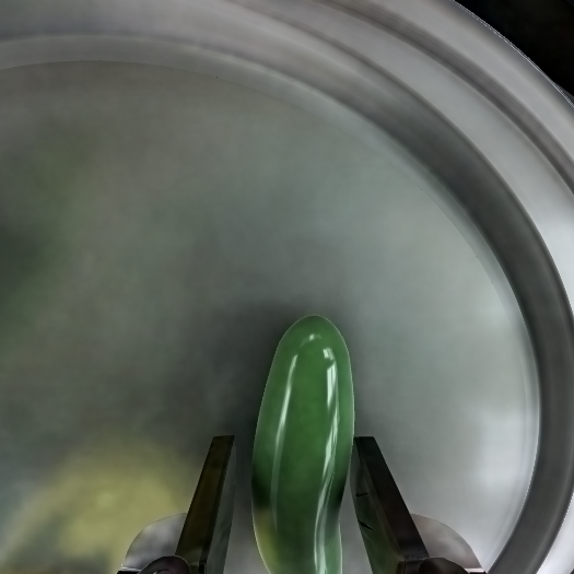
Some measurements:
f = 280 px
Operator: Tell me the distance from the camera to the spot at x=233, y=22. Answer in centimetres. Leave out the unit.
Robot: 7.0
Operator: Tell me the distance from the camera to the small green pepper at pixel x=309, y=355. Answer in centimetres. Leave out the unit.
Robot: 6.9
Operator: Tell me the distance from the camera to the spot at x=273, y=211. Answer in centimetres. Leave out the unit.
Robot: 8.3
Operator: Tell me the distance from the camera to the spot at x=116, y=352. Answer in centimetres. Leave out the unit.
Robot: 9.1
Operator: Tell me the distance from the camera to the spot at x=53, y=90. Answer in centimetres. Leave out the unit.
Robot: 7.7
